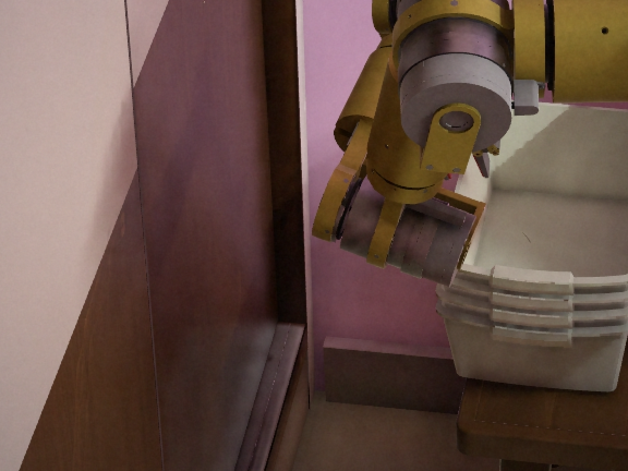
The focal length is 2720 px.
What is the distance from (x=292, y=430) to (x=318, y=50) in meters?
0.536

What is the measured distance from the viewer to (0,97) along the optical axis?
2106 millimetres

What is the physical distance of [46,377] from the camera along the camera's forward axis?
2.325 metres

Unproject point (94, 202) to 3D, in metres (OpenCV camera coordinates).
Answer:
(-0.197, -0.030, 2.438)

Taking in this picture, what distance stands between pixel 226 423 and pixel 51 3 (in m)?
1.205

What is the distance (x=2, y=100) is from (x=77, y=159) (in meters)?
0.257

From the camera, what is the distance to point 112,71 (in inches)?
96.96

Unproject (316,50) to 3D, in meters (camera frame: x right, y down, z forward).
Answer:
(0.003, -0.234, 3.441)

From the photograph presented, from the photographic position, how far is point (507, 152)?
129.34 inches

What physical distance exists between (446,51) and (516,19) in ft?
0.230

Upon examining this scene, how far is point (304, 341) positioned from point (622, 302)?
2.444 ft

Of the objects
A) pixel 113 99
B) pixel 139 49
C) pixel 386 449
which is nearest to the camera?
pixel 113 99

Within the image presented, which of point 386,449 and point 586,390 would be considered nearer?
point 586,390

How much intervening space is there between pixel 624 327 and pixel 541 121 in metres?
0.340

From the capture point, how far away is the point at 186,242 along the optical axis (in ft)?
9.936

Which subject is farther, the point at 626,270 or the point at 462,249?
the point at 626,270

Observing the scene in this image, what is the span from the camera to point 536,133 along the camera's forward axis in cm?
326.5

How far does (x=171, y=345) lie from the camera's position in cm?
299.4

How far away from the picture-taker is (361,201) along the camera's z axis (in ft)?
8.483

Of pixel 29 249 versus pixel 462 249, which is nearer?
pixel 29 249

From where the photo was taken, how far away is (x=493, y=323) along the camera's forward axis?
3036 millimetres

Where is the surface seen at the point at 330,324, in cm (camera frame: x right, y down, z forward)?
(2.3, 12.2, 371.7)

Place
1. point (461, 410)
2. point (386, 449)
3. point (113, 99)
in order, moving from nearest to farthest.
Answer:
point (113, 99) → point (461, 410) → point (386, 449)
